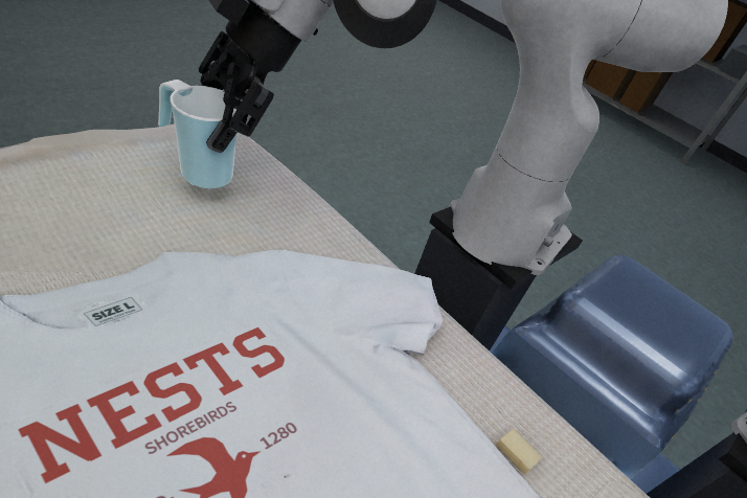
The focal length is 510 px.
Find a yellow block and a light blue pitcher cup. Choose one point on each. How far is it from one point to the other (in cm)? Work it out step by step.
Yellow block: pixel (526, 453), depth ≈ 53.5 cm
Light blue pitcher cup: pixel (197, 161), depth ≈ 64.4 cm
Difference in the image plane ≈ 51.4 cm
Depth difference = 64.4 - 53.5 = 10.9 cm
Total distance = √(difference in the image plane² + depth difference²) = √(51.4² + 10.9²) = 52.5 cm
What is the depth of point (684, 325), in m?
0.732
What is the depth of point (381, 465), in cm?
49.7
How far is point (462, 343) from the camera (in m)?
0.639
